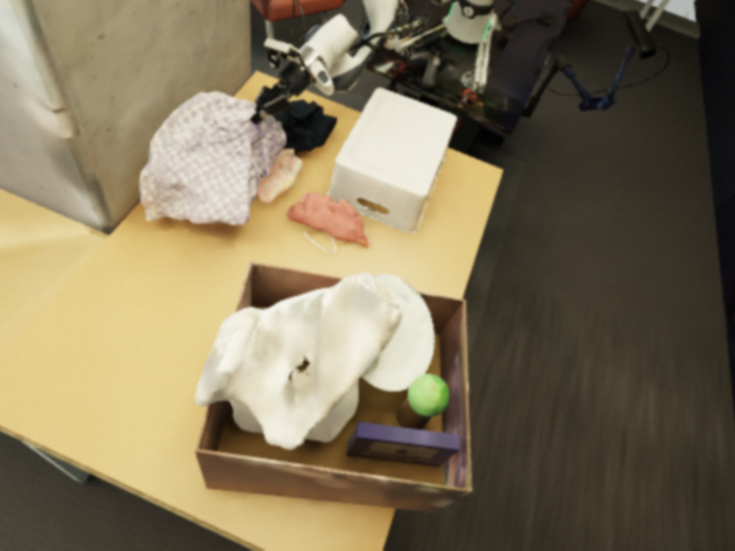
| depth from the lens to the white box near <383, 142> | 1.5 metres |
